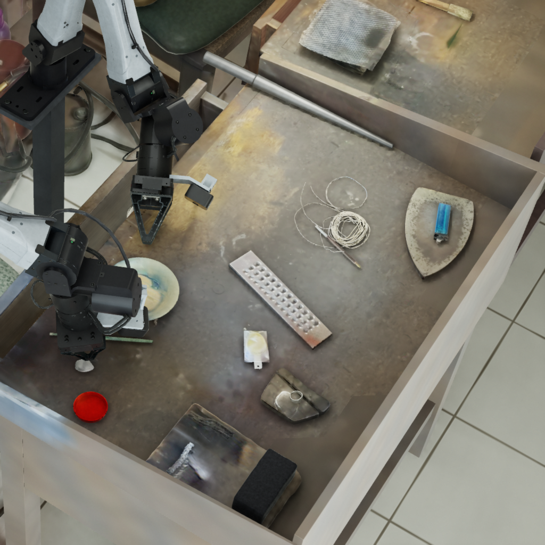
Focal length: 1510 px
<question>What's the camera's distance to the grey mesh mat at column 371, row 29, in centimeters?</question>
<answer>275</answer>
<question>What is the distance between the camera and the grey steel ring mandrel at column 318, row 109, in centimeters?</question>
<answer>267</answer>
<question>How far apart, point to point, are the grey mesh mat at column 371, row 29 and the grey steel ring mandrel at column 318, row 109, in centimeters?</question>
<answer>20</answer>
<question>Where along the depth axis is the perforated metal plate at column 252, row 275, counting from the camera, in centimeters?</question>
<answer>245</answer>
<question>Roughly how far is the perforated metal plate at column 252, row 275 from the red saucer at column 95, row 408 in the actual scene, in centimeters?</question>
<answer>35</answer>
